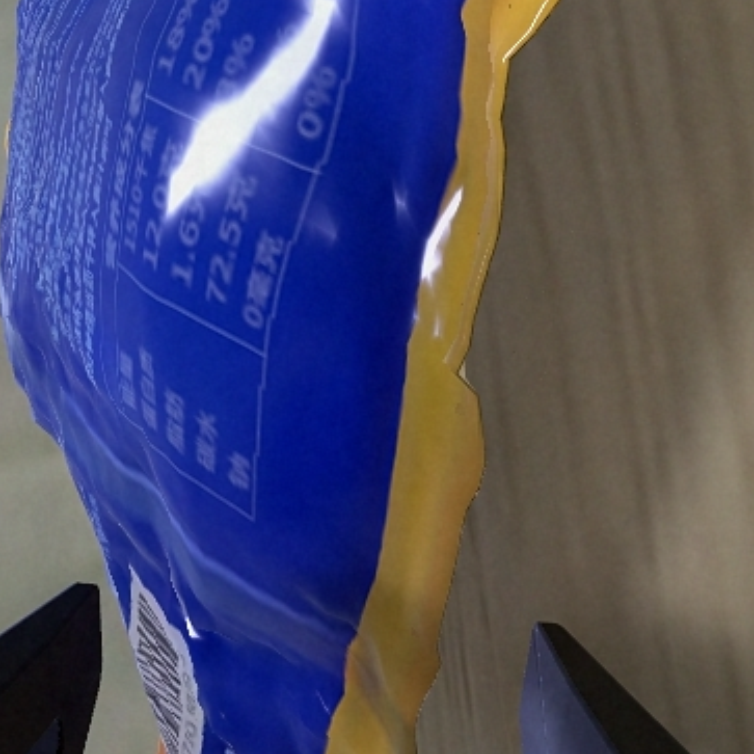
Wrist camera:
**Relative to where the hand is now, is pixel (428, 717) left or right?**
right

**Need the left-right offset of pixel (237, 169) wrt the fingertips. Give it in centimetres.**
left 0.9

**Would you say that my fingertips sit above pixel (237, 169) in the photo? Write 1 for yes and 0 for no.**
0

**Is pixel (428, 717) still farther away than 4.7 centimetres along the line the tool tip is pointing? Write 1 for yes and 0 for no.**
0

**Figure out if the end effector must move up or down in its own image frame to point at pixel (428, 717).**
down

